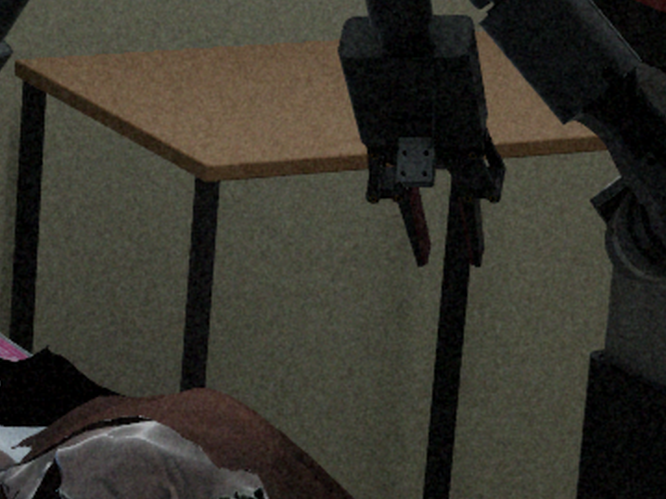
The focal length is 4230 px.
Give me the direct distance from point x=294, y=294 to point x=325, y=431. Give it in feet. 0.6 feet.
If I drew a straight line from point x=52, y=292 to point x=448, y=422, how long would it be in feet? 1.9 feet.
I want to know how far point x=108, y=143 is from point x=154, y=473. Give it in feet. 6.9 feet.
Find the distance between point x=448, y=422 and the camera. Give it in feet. 17.6 feet.
